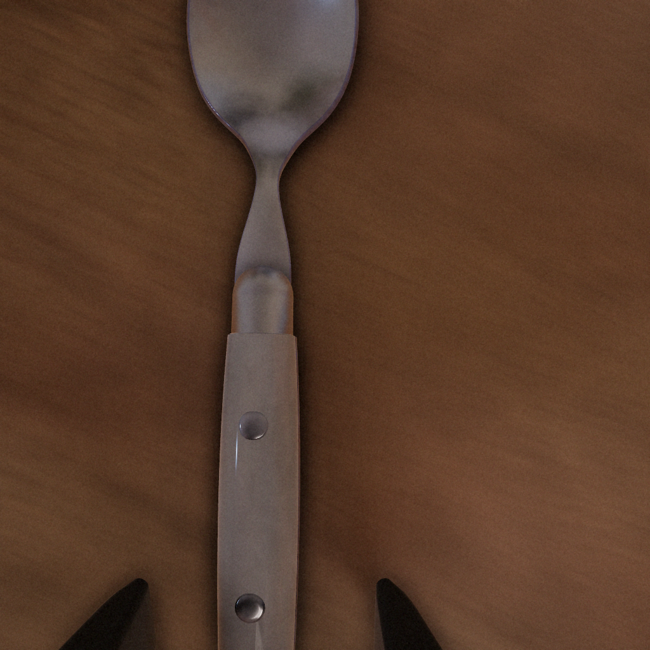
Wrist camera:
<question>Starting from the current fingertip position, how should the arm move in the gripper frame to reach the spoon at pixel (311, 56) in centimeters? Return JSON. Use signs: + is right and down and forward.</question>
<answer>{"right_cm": 0.9, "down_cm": -9.6, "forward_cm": 5.1}</answer>
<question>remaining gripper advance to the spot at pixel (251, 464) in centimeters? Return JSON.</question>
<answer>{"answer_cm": 0.6}</answer>
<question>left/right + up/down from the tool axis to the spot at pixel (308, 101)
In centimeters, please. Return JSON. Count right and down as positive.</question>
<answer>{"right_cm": 0.8, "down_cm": -8.8}</answer>
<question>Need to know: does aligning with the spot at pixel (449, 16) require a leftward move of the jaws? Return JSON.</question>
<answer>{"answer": false}</answer>
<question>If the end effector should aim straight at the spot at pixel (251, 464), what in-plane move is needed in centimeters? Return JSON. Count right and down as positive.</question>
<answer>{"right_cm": -0.1, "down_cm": -2.7}</answer>
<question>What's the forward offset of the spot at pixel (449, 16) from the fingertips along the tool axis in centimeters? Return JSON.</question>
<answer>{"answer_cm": 5.8}</answer>
